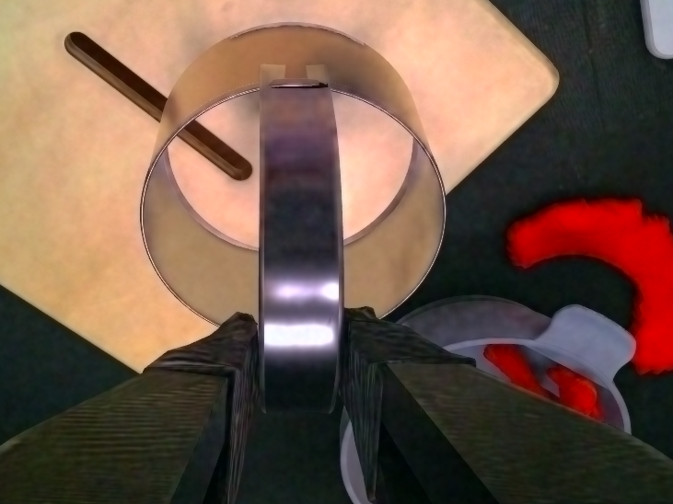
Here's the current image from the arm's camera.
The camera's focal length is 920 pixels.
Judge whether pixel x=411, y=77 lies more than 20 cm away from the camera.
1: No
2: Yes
2: Yes
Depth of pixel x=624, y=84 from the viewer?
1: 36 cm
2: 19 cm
1: 36 cm
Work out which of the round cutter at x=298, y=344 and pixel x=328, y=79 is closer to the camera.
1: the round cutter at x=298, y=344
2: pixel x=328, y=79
1: the round cutter at x=298, y=344
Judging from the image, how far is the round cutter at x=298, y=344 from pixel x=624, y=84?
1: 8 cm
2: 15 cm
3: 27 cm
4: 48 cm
3: 27 cm
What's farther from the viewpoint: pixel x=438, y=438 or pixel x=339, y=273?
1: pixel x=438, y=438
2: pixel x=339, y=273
2: pixel x=339, y=273
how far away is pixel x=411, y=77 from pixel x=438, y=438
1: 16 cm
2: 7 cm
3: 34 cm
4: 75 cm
1: 16 cm
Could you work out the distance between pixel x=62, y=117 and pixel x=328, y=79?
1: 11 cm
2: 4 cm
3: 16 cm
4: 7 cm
1: 11 cm
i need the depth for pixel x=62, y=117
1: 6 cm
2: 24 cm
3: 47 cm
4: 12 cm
2: 24 cm
